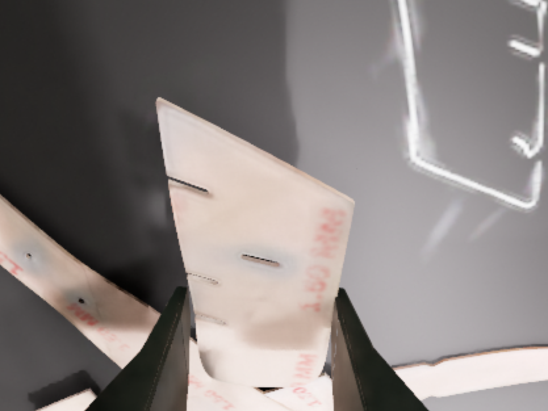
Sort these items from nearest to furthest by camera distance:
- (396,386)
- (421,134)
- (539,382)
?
1. (396,386)
2. (421,134)
3. (539,382)

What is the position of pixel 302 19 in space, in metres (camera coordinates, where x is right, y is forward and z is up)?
(0.008, 0.130, 0.051)

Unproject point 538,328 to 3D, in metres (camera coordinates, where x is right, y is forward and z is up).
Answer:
(0.123, 0.205, -0.056)

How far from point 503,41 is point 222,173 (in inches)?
3.71

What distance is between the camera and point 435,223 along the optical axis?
0.556 feet

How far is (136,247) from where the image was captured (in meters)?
0.17

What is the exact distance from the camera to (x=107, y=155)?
0.491ft

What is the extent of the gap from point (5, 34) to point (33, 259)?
3.17 inches

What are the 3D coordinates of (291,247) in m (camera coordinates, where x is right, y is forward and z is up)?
(0.004, 0.121, -0.010)

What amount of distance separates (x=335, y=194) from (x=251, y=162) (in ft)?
0.07

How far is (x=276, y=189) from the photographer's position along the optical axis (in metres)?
0.11

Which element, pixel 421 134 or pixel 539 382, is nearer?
pixel 421 134

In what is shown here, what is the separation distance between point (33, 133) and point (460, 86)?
0.13 m

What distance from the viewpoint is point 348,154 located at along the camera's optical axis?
0.15 metres

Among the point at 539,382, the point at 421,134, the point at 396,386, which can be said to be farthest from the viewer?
the point at 539,382

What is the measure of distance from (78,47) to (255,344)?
103mm

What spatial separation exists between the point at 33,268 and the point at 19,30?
8.6 centimetres

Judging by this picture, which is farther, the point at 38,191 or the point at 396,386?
the point at 38,191

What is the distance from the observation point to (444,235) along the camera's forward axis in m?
0.17

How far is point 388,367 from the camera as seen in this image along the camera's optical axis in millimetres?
105

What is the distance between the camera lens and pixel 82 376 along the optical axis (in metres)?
0.21

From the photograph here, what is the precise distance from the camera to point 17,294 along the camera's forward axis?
18.0 centimetres
